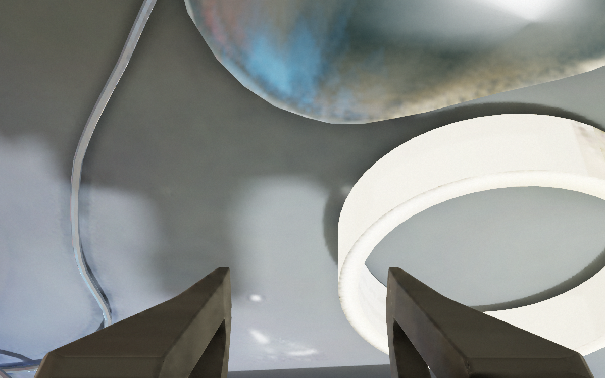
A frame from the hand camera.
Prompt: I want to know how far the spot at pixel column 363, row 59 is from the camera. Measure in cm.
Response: 13.8

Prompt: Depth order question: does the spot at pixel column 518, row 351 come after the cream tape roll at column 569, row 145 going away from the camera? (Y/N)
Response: N

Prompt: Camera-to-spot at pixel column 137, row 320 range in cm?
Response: 13.8

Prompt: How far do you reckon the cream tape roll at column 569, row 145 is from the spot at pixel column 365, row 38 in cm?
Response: 7.1

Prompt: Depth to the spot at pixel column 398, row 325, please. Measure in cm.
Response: 18.0

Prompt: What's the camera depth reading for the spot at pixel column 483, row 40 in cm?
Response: 13.2

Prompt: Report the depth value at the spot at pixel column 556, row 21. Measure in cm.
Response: 12.8

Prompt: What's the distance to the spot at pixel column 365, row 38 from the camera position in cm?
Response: 13.4

